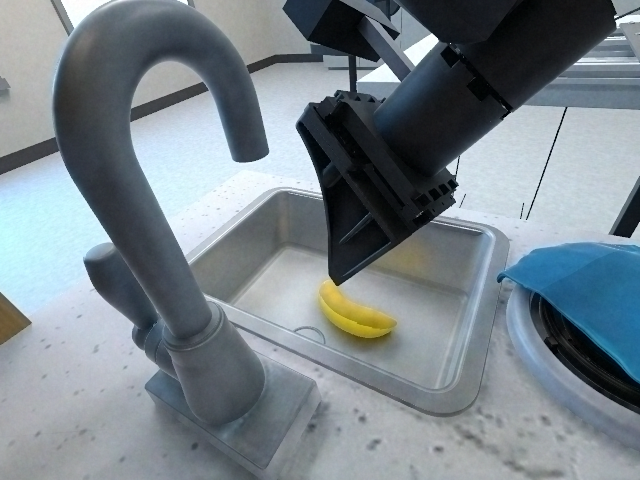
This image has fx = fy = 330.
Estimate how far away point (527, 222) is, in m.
0.296
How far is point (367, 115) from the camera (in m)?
0.199
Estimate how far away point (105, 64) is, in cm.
9.1
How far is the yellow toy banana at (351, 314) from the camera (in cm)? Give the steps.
Actual size ≈ 7.2 cm
Endpoints: (318, 293), (383, 334)
Size in the image = √((383 - 318)² + (334 - 293)²) = 77 px
Depth = focal length × actual size / size in the image = 330 × 7.2 / 77 = 30.9 cm
